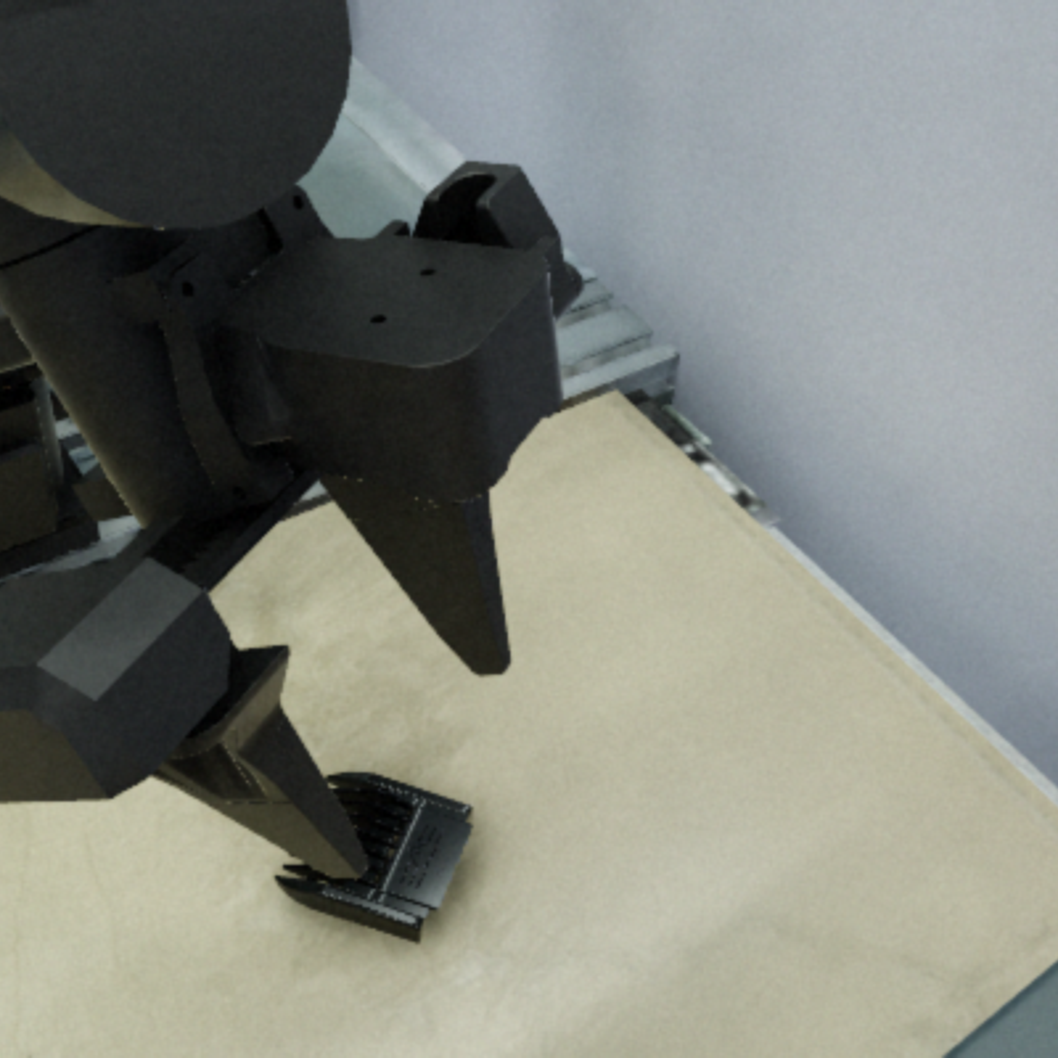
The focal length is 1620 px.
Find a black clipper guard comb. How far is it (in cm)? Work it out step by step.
Pixel: (371, 802)
Endpoints: (351, 922), (398, 780)
Size in the image = sqrt((398 - 351)**2 + (922 - 780)**2) = 150 px
Physical size ~ 4.9 cm
Depth = focal length * physical size / size in the image = 1620 * 4.9 / 150 = 52.9 cm
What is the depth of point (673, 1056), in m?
0.469
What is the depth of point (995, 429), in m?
0.560
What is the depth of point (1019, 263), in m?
0.524
